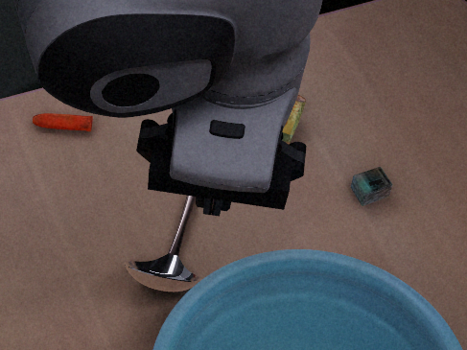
Across, is the small dark green block bigger than 1 in? (yes/no)
Yes
How far off is the small dark green block from whoever took this picture?
43.3 in
